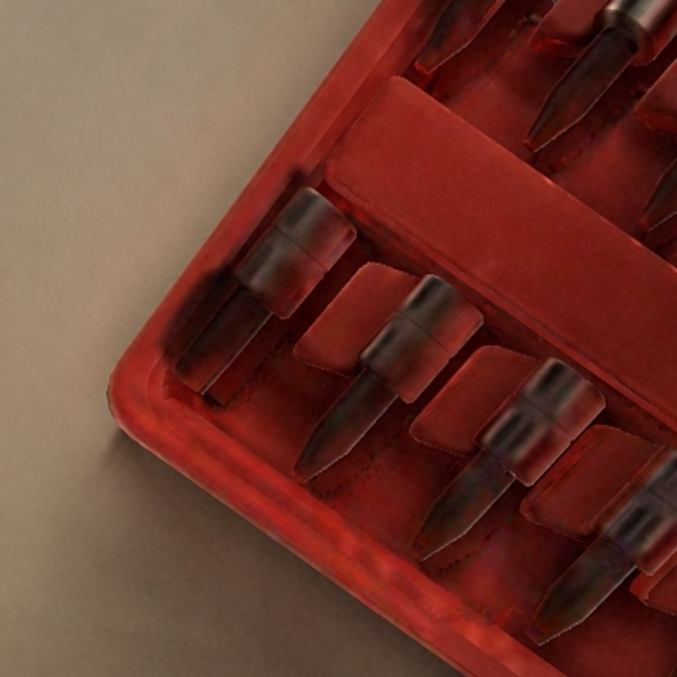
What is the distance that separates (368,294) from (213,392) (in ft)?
0.10

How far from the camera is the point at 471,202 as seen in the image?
122mm

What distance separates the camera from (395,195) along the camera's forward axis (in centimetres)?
12.3

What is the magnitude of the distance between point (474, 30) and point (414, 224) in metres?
0.03

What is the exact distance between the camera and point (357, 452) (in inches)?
5.10

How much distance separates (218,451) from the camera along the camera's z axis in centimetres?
11.9

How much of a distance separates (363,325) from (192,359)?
0.093ft

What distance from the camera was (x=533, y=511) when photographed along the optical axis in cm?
12.3

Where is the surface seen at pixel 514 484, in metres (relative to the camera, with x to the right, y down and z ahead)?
(0.030, 0.025, 0.129)

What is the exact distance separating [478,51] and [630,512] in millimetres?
79

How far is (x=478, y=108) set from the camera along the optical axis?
13.1 cm

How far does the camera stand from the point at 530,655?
0.411 feet

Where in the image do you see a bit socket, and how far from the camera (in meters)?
(666, 519), 0.115 meters

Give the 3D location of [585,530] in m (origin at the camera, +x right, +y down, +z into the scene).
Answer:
(0.040, 0.032, 0.123)

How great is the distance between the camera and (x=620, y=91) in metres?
0.13
